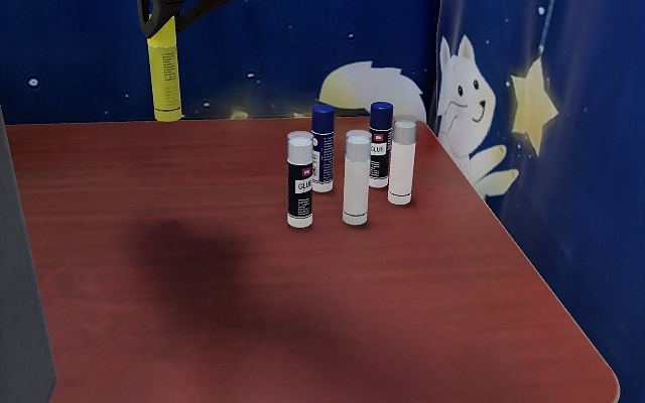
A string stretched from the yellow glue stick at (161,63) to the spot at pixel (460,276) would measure 12.9 inches.
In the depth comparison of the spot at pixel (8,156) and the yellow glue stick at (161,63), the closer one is the spot at pixel (8,156).
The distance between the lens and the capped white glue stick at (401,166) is 27.3 inches.
